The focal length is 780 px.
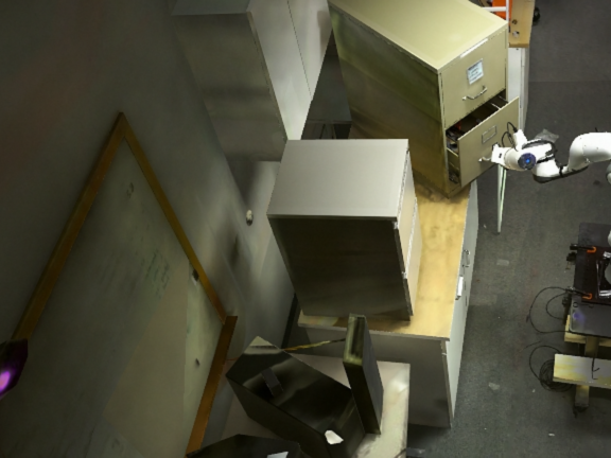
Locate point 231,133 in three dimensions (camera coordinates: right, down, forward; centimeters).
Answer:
(-30.2, -39.4, 321.0)

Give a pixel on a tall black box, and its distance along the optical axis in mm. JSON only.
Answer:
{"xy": [358, 345], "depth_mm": 2718}

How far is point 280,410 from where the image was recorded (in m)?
2.865

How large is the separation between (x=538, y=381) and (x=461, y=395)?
387mm

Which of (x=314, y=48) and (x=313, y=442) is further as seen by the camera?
(x=314, y=48)

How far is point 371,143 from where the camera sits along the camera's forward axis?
2935 millimetres

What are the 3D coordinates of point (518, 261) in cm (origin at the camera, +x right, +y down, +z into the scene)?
(119.4, 18.2, 435.5)

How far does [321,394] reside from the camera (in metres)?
2.858

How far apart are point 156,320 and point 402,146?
1.092m

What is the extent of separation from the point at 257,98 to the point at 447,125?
81.0 centimetres

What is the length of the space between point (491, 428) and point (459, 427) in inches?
6.01

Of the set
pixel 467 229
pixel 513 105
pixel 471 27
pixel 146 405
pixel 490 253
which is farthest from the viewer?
pixel 490 253

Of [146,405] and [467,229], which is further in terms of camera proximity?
[467,229]

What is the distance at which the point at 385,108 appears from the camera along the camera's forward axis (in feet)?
11.702

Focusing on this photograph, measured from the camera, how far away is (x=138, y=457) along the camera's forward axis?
2.644m

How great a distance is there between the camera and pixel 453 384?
363.4 centimetres

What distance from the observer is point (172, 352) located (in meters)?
2.872

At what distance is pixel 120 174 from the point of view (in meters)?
2.465
